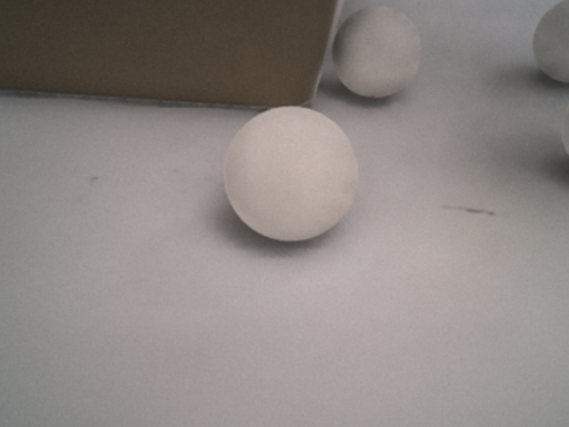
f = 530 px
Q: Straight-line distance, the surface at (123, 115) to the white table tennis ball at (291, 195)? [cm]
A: ~12.9 cm.
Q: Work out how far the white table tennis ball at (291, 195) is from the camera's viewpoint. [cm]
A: ~14.3 cm.
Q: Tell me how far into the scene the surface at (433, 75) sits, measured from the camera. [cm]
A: ~27.3 cm.
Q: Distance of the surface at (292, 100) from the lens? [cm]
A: ~23.5 cm.
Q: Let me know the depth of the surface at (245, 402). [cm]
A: ~12.3 cm.
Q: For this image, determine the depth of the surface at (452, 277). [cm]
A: ~15.4 cm.
